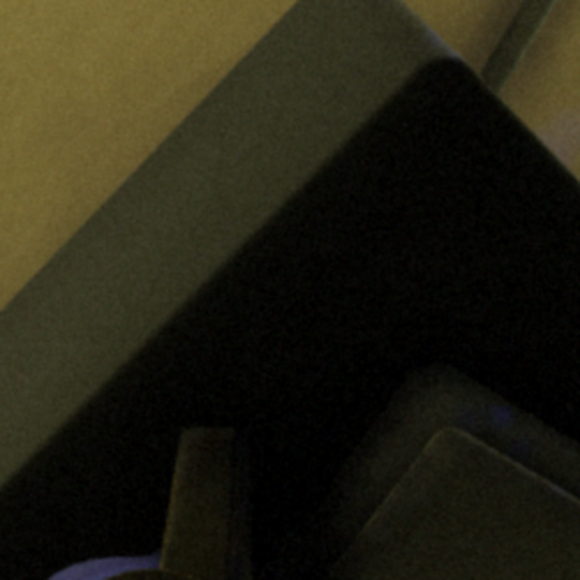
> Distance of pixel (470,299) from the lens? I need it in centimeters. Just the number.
15.6
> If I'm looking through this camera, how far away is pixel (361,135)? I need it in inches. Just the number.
5.9
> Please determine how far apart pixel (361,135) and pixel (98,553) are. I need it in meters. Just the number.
0.058
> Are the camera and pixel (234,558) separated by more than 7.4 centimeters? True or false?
True
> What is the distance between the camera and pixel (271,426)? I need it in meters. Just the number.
0.160
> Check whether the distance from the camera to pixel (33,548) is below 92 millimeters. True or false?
False
